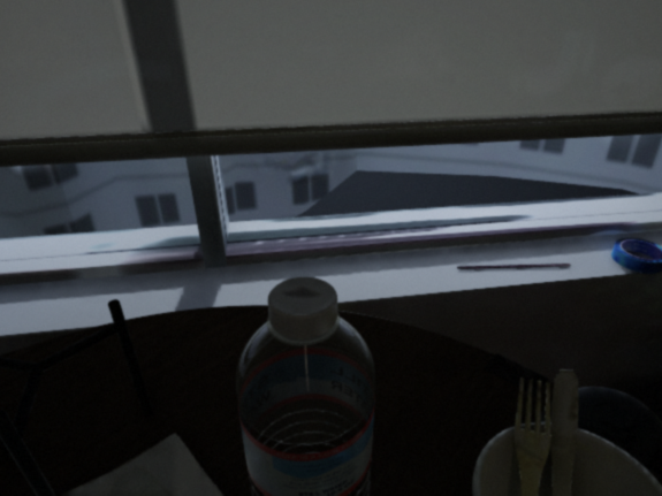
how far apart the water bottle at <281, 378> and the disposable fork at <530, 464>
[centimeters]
14 cm

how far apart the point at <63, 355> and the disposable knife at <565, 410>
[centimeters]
30 cm

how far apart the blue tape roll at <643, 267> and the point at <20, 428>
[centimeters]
99 cm

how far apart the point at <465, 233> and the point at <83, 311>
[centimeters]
73 cm

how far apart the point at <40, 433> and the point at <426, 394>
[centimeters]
31 cm

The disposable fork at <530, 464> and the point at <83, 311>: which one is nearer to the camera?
the disposable fork at <530, 464>

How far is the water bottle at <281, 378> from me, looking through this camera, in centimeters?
19 cm

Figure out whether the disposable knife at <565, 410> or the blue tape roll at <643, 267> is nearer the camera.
the disposable knife

